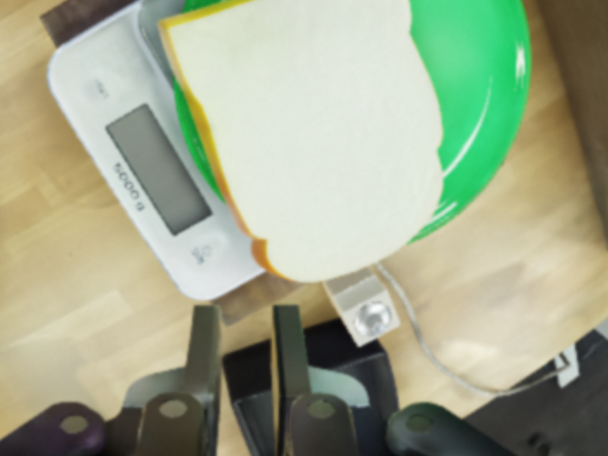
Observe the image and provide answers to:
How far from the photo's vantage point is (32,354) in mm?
461

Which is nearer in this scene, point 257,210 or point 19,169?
point 257,210

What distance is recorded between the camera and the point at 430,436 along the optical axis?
0.334 ft

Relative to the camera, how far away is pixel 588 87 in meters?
0.460

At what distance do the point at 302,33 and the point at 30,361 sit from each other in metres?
0.394

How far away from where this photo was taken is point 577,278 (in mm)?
586

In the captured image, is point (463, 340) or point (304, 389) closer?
point (304, 389)

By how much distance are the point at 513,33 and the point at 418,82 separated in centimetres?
6.8

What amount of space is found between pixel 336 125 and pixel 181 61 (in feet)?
0.230

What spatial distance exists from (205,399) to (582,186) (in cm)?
53.0

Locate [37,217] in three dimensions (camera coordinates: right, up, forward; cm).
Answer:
(-20.7, 0.5, 41.8)

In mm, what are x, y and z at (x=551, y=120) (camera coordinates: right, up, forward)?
(234, 94, 504)

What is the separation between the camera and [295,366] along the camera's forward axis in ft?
0.409

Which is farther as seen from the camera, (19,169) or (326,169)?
(19,169)

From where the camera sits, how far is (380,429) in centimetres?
11.2

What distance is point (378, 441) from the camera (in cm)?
10.9

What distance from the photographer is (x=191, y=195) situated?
0.907 ft
